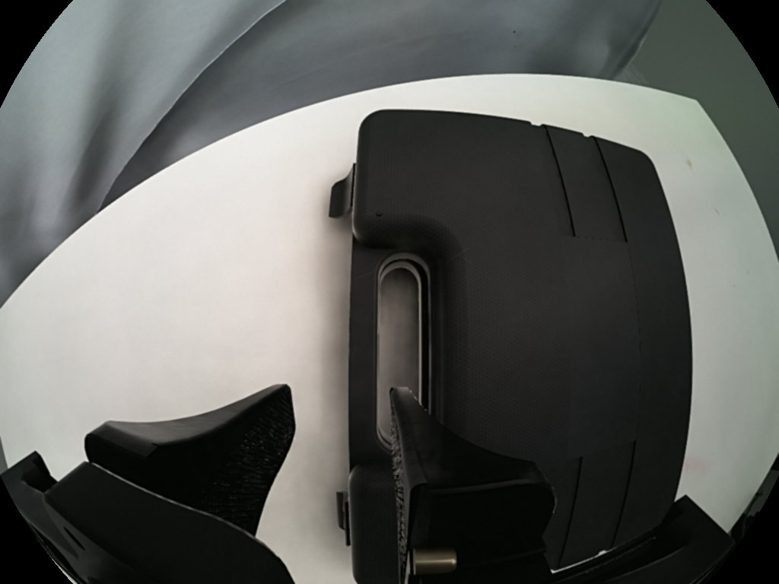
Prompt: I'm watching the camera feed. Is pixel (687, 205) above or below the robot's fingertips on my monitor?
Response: above

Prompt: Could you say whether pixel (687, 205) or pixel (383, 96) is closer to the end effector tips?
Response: pixel (383, 96)

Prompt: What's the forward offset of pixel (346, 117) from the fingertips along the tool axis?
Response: approx. 13.3 cm

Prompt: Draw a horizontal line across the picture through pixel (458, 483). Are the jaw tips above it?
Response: yes

